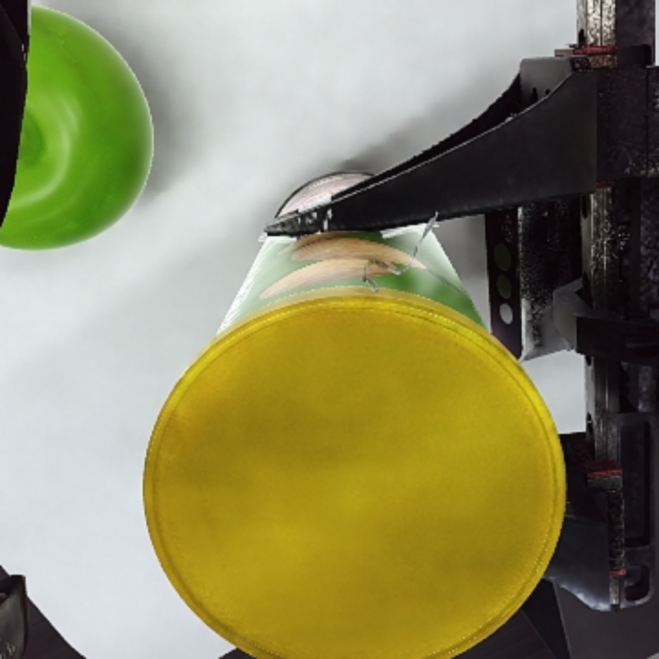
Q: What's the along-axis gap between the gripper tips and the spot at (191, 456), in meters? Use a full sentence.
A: Only counting the approach direction, the spot at (191, 456) is forward of the fingertip plane by 0.026m.
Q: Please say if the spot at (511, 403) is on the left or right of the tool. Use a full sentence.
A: Horizontally, the spot at (511, 403) is offset from the gripper to the right.
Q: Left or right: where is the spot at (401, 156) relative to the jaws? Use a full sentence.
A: The lateral correction needed for the spot at (401, 156) is to the right.
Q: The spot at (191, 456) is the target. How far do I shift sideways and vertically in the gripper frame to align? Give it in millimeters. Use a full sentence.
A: Aligning the claw with the spot at (191, 456) in the gripper's own frame takes 26mm to the left and 12mm up.
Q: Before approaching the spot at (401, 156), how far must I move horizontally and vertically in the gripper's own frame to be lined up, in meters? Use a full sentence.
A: The alignment correction needed for the spot at (401, 156) in the gripper's frame is 0.020m to the right and 0.050m up.
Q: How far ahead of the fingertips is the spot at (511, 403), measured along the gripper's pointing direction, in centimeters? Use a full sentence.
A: The forward distance from the fingertips along the gripper's axis to the spot at (511, 403) is 2.6cm.
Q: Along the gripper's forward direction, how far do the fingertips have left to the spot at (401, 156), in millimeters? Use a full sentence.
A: Only counting the approach direction, the spot at (401, 156) is forward of the fingertip plane by 232mm.
